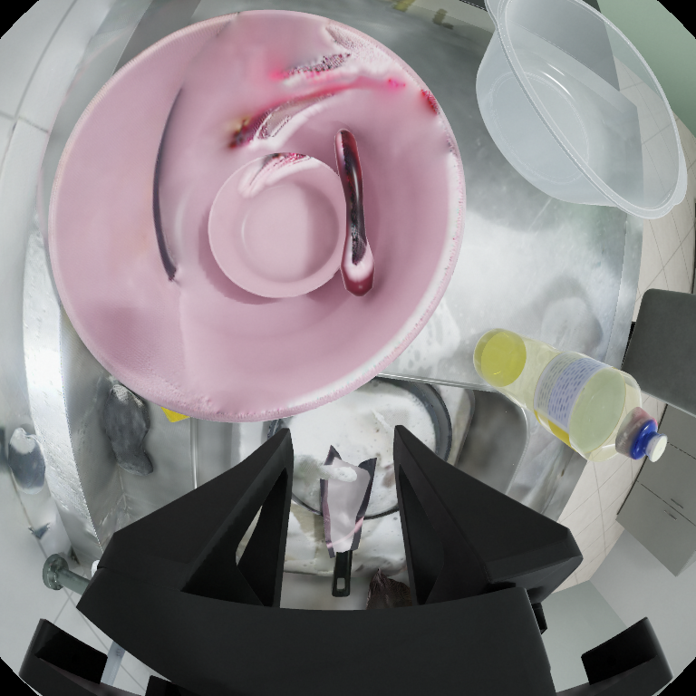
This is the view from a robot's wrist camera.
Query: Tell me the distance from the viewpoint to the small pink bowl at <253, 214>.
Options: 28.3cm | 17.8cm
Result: 28.3cm
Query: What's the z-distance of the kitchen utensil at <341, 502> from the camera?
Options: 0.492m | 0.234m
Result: 0.492m
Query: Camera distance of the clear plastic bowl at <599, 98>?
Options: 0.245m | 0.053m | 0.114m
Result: 0.245m
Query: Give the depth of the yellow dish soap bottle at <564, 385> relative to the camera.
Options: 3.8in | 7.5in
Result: 7.5in
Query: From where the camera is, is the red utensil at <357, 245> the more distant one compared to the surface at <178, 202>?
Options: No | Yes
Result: No
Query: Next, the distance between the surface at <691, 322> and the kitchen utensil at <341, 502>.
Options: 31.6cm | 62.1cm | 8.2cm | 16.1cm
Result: 62.1cm
